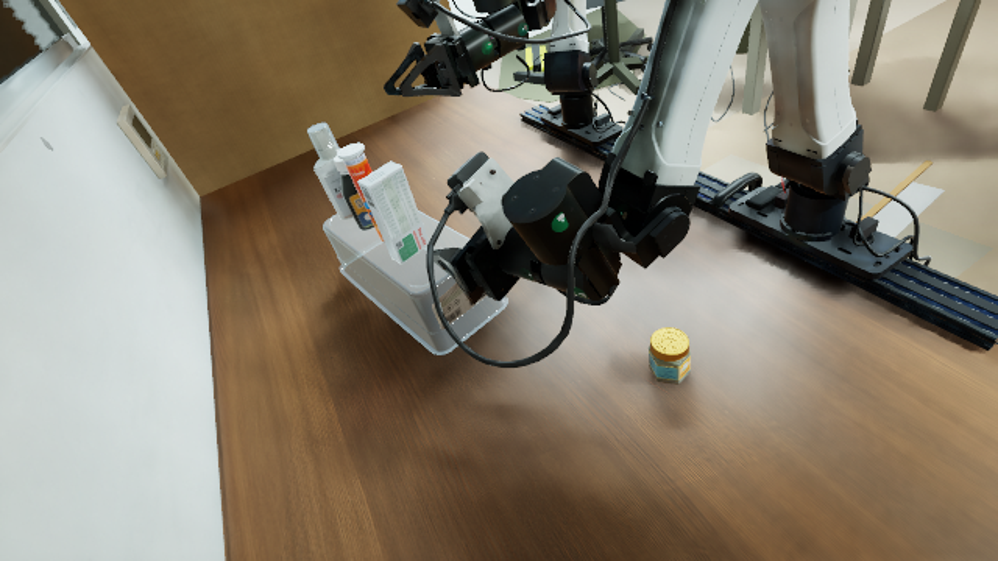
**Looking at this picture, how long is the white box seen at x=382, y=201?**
Approx. 12.4 cm.

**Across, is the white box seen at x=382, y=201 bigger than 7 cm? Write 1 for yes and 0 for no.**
0

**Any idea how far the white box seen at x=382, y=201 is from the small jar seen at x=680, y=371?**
Approx. 38.8 cm.

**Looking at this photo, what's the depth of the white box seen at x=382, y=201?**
Approx. 58.7 cm.

